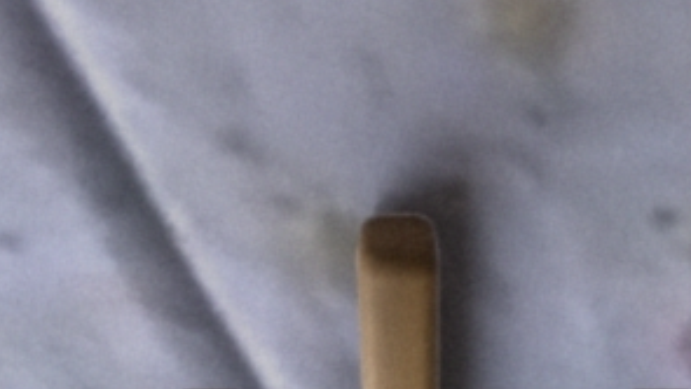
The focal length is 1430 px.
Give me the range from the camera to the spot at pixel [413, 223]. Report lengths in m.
0.124 meters
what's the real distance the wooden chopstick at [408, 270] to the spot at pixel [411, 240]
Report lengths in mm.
3 millimeters
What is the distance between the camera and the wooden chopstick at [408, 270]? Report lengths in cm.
12.2 centimeters
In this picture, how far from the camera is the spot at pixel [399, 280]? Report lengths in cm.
12.2 centimeters
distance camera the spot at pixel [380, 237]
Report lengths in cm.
12.3 centimeters
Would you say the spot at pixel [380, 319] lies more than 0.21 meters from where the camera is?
no
